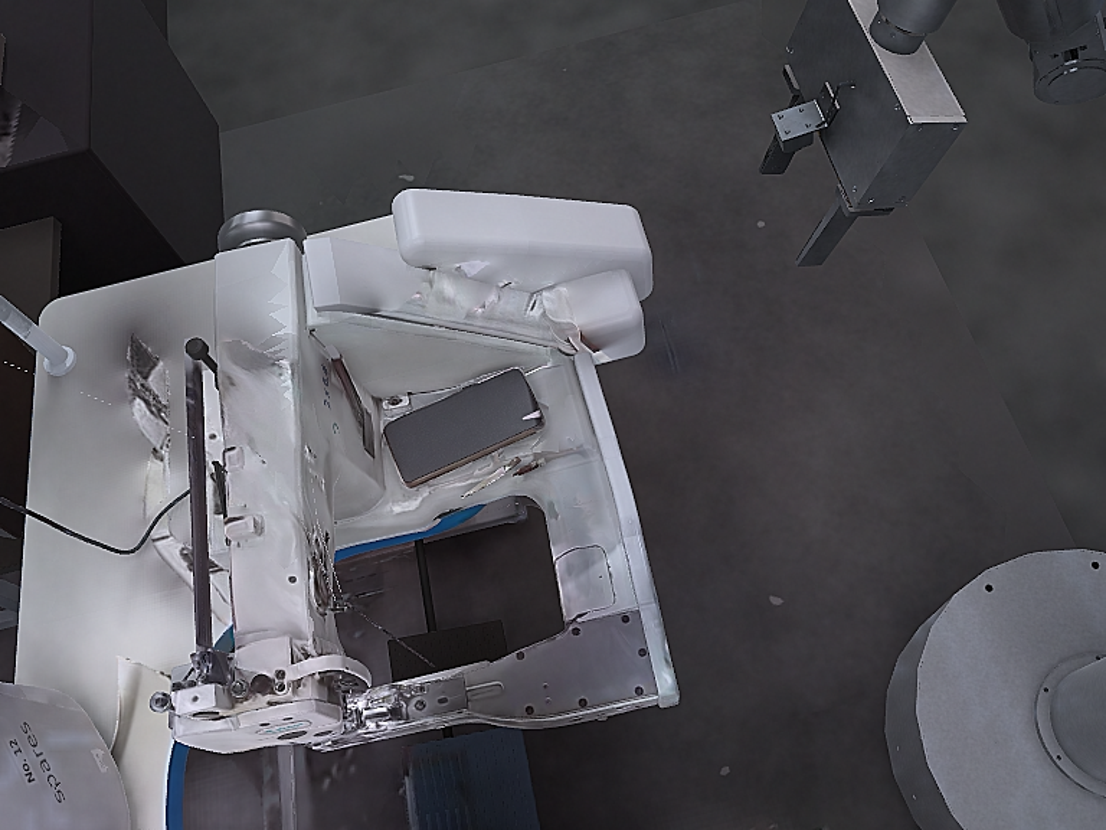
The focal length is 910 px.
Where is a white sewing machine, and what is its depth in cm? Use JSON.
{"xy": [477, 307], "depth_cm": 94.7}
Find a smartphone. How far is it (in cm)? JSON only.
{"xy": [416, 444], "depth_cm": 97.5}
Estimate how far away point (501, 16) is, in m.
2.410
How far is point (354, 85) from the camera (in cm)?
236.5
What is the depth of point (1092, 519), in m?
1.658
